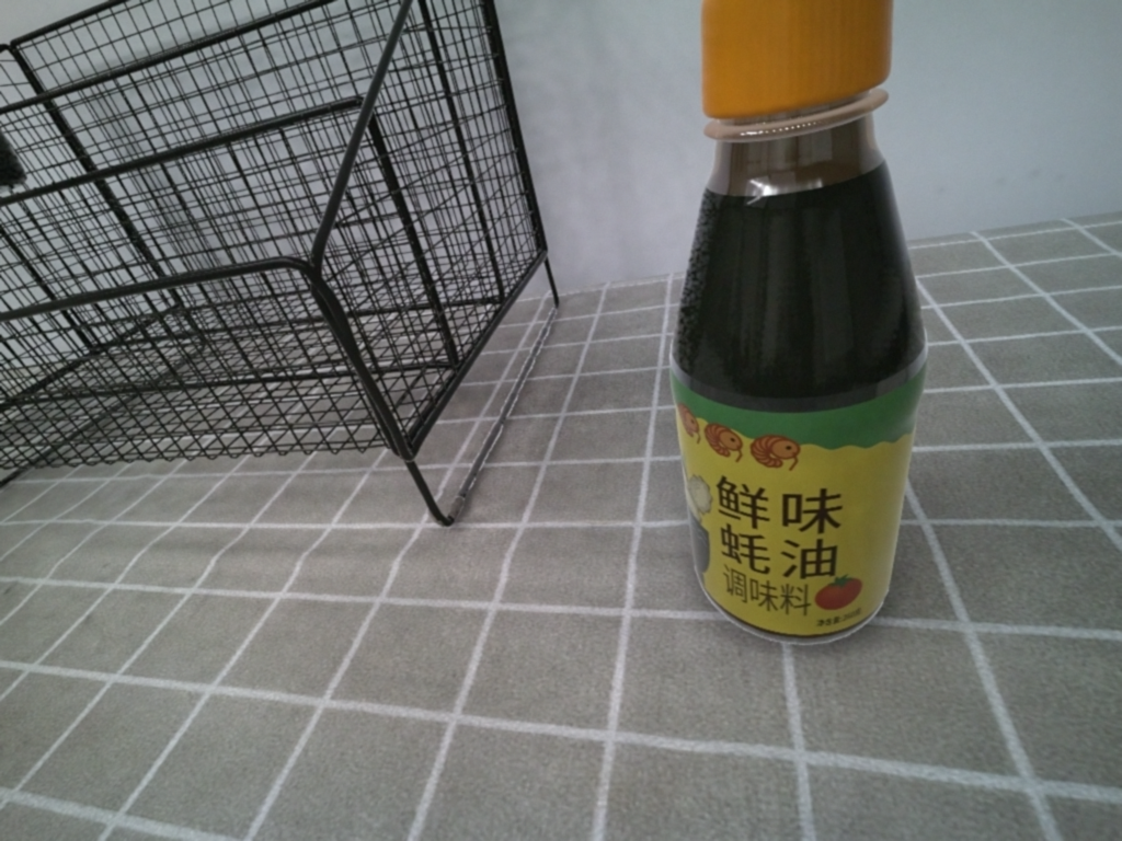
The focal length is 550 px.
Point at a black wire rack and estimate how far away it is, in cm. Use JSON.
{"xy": [324, 303], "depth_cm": 16.9}
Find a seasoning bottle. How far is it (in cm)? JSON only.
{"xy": [800, 562], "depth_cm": 13.2}
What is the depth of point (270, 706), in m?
0.179
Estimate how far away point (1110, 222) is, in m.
0.316
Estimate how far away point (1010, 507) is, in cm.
17.8
